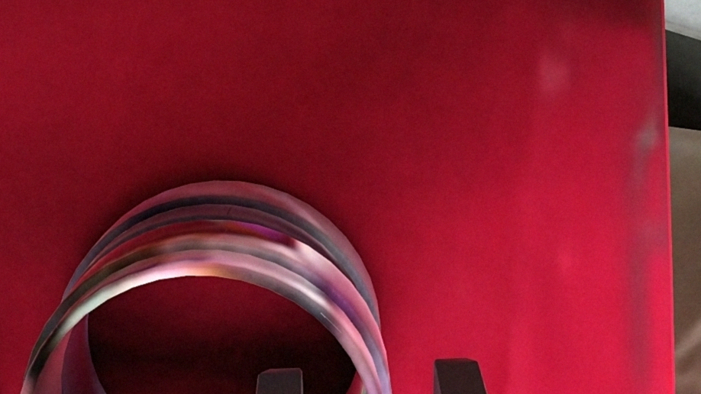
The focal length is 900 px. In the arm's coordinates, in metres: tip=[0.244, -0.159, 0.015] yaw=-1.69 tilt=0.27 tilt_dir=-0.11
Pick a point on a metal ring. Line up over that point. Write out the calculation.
Metal ring: at (170, 247)
Spot straight below the gripper: (365, 358)
Error right in the picture ≈ -0.036 m
Error up in the picture ≈ 0.032 m
Picture right, in the arm's axes = (cos(yaw), sin(yaw)) = (cos(-1.69), sin(-1.69)) = (-0.119, -0.993)
Picture up, in the arm's axes = (-sin(yaw), cos(yaw)) = (0.993, -0.119)
Move = error right × picture right + error up × picture up = -0.036 × (-0.119, -0.993) + 0.032 × (0.993, -0.119) = (0.036, 0.032) m
New position = tip + move = (0.244, -0.159) + (0.036, 0.032) = (0.280, -0.127) m
Length of the move = √(0.036² + 0.032²) = 0.048 m
Lined up already (within 0.02 m)? 0.048 ≥ 0.02, so no
